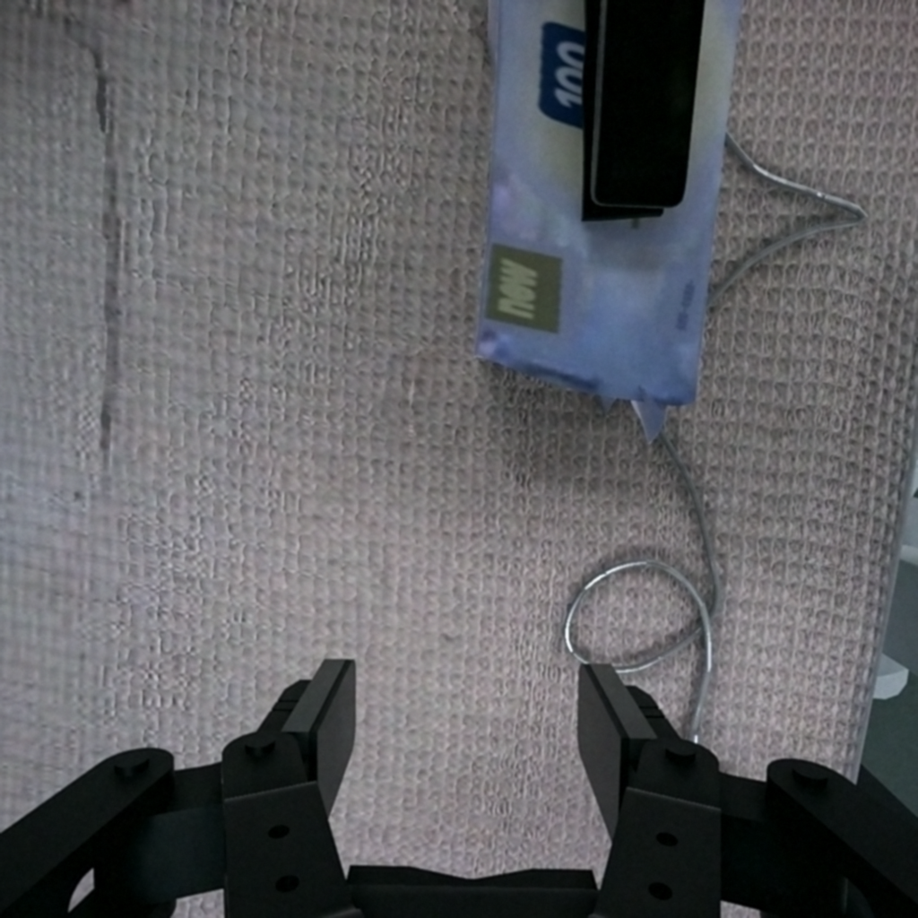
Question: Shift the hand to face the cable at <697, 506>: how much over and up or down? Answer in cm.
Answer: right: 12.1, then up: 2.0

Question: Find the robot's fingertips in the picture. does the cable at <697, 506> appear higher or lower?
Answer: higher

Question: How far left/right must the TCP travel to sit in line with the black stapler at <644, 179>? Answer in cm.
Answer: right: 5.2

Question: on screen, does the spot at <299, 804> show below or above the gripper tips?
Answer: below

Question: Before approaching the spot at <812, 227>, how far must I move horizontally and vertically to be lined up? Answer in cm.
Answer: right: 16.9, then up: 15.8

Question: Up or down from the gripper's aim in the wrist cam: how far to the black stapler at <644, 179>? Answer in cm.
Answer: up: 13.7

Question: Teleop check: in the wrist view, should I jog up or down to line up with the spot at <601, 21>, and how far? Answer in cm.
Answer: up: 18.1

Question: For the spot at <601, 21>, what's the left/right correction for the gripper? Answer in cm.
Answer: right: 3.9

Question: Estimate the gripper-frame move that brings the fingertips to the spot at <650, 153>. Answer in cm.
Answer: right: 5.3, then up: 14.3, then forward: 4.7

